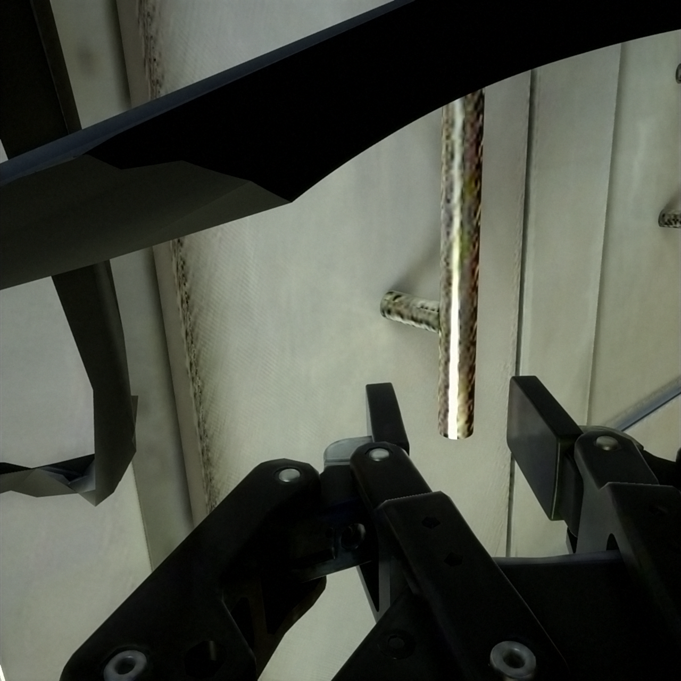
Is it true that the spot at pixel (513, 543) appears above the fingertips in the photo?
no

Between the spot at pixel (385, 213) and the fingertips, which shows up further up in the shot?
the spot at pixel (385, 213)

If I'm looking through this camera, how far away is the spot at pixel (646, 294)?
357 mm

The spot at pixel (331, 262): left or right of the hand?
left

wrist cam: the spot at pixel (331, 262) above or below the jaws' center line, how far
36 mm up

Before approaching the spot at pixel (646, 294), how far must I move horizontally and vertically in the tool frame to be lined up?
154 mm right; 15 mm down

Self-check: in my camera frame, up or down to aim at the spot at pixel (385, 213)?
up

